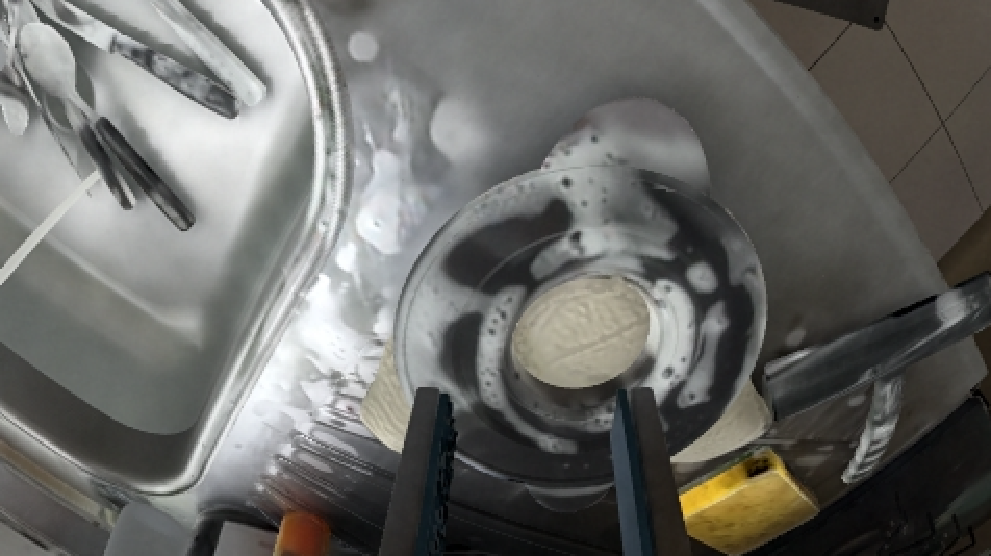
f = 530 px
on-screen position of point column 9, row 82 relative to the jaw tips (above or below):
above
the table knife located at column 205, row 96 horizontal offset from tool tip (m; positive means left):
0.193
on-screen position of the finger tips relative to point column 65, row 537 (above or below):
above
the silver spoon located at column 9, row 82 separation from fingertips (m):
0.421
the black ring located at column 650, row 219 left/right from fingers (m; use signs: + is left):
-0.036
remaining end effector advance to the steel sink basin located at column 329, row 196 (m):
0.062
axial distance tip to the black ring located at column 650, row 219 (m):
0.052
